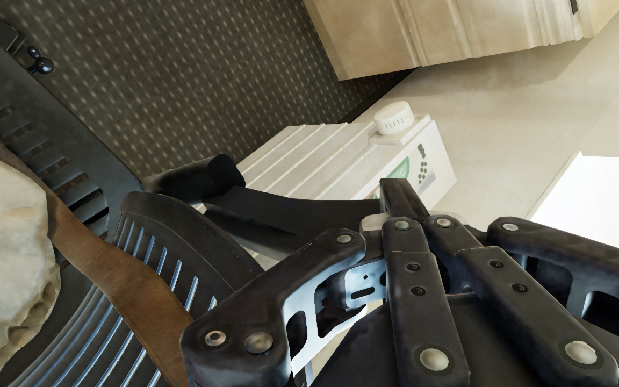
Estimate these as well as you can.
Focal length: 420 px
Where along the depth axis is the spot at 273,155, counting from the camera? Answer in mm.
Approximately 886mm

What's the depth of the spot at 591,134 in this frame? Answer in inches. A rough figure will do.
Approximately 25in

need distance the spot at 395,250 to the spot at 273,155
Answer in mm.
Approximately 786mm

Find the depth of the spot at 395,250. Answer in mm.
Approximately 112mm

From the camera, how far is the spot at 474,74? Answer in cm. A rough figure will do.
Approximately 106cm

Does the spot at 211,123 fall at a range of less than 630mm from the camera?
No

